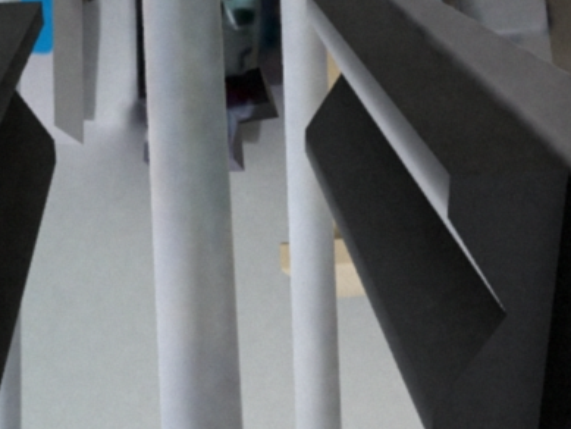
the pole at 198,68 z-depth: 0.155 metres
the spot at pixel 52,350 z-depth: 1.520 metres
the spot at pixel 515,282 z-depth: 0.071 metres
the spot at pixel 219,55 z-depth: 0.159 metres
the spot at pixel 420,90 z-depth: 0.087 metres
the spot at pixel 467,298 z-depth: 0.078 metres
